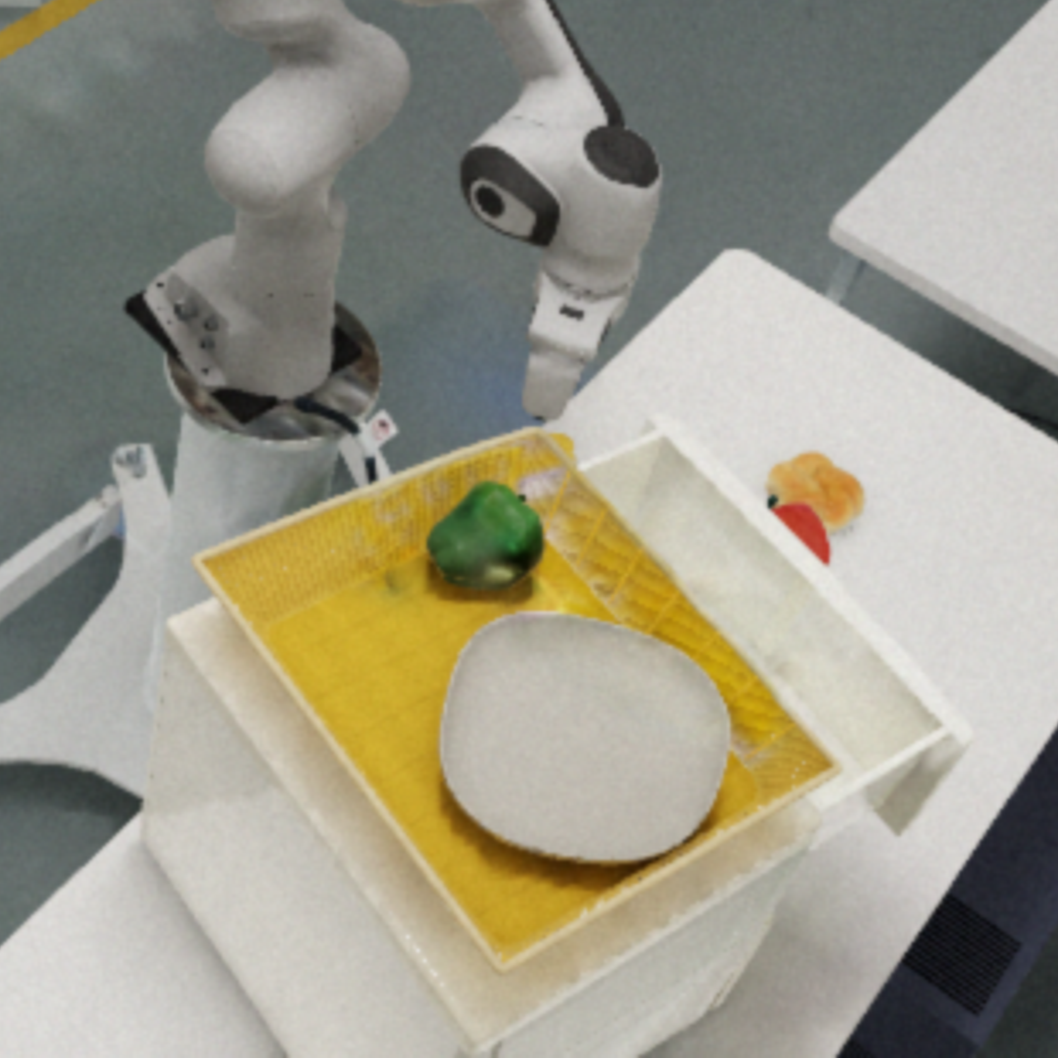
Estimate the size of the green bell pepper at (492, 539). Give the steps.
Physical size: about 8.8 cm
Edge pixels: (449, 583), (526, 505)
Apparent size = sqrt((526 - 449)^2 + (583 - 505)^2) = 110 px
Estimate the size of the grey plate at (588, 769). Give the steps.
Physical size: about 21.5 cm
Edge pixels: (444, 705), (723, 775)
Apparent size = sqrt((723 - 444)^2 + (775 - 705)^2) = 288 px
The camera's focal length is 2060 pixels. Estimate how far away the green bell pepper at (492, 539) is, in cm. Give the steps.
Depth = focal length * physical size / apparent size = 2060 * 8.8 / 110 = 164.8 cm
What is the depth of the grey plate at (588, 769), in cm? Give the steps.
Depth = focal length * physical size / apparent size = 2060 * 21.5 / 288 = 153.8 cm
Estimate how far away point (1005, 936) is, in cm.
229.0
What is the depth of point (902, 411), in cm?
233.3
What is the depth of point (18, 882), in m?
2.637
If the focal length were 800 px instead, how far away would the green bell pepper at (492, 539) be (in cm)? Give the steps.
Depth = focal length * physical size / apparent size = 800 * 8.8 / 110 = 64.0 cm
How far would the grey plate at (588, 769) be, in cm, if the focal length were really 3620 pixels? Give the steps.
Depth = focal length * physical size / apparent size = 3620 * 21.5 / 288 = 270.2 cm
